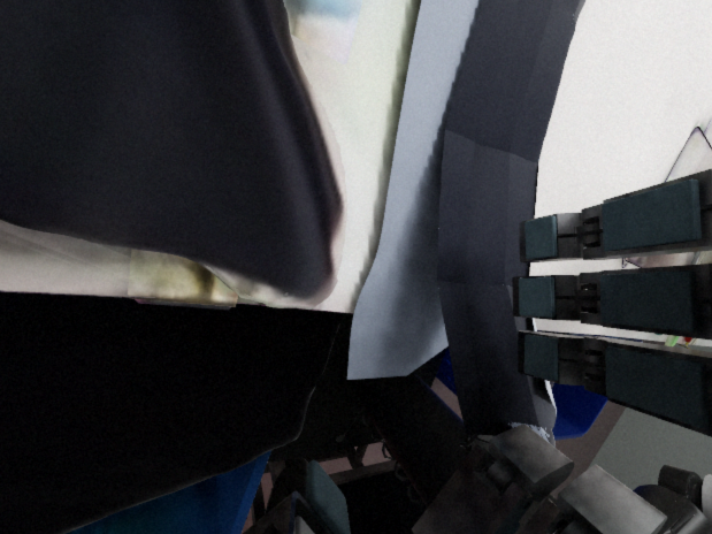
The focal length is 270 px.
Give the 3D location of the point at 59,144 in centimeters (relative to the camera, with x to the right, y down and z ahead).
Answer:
(-11.0, -4.4, 9.5)

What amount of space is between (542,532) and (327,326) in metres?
0.246

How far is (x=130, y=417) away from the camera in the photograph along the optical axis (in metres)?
0.233

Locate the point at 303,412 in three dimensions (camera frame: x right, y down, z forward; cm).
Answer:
(-7.8, 21.0, 36.7)

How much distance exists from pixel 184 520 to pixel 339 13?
2.396ft

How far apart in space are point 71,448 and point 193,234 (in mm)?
268

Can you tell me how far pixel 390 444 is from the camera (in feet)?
1.771

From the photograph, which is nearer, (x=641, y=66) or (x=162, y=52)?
(x=162, y=52)

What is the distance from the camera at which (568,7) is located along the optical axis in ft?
0.686

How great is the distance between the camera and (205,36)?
0.113m

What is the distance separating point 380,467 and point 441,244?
899 millimetres

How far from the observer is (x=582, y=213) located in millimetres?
149

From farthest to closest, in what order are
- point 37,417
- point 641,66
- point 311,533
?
point 641,66, point 37,417, point 311,533

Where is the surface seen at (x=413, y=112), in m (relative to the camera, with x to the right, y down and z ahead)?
(0.035, -0.098, 0.180)

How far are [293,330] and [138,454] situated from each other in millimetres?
198

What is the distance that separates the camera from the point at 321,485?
0.091 metres

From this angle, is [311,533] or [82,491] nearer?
[311,533]

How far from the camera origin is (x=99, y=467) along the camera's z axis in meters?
0.243

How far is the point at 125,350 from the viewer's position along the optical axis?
213mm

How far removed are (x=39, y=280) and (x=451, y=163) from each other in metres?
0.243

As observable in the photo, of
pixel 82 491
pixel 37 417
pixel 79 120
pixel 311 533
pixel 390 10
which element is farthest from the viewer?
pixel 82 491

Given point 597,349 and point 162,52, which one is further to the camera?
point 597,349

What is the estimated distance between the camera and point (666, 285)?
0.357ft
